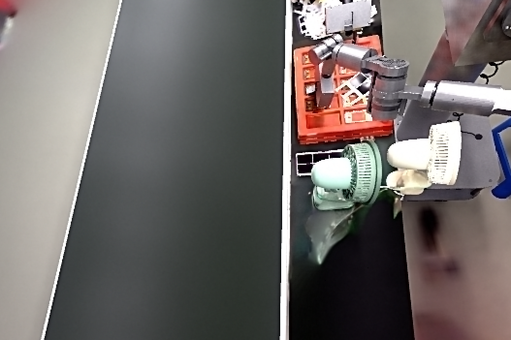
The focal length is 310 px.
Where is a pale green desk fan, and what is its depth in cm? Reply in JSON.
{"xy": [354, 173], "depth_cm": 88.7}
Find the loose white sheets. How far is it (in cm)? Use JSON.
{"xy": [316, 28], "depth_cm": 137.2}
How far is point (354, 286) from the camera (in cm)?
102.4
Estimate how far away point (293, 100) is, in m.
1.302
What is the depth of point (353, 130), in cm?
113.3
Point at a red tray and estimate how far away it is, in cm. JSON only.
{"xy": [309, 125], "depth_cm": 120.0}
